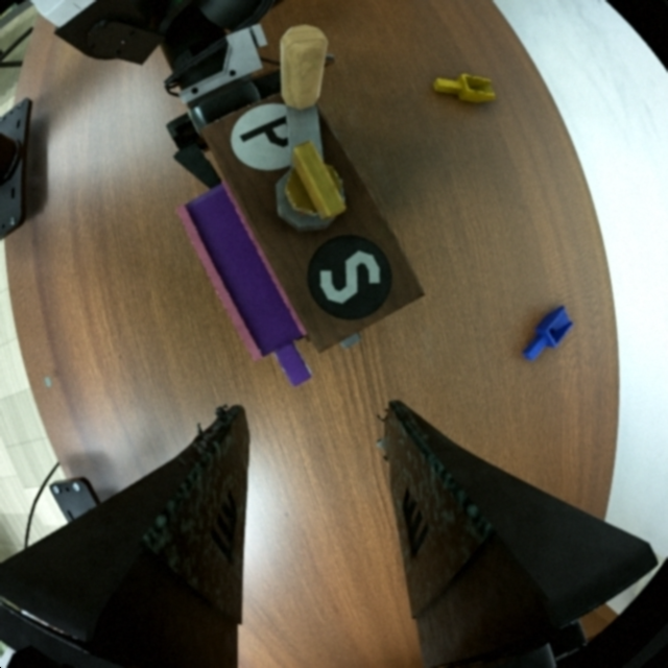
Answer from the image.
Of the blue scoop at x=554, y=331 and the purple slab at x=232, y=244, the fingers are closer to the purple slab.
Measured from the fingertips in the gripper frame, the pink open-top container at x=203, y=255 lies 0.07 m left, 0.02 m up and 0.12 m forward.
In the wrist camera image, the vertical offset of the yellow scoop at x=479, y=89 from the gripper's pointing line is 0.20 m up.
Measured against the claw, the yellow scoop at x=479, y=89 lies right.
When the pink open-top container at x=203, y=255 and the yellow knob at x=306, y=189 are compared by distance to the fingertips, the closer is the yellow knob.
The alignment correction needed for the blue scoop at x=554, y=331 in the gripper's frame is 0.30 m right and 0.10 m down.
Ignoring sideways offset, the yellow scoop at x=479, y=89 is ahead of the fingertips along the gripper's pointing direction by 0.33 m.
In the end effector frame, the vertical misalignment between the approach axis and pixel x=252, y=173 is 0.07 m up.
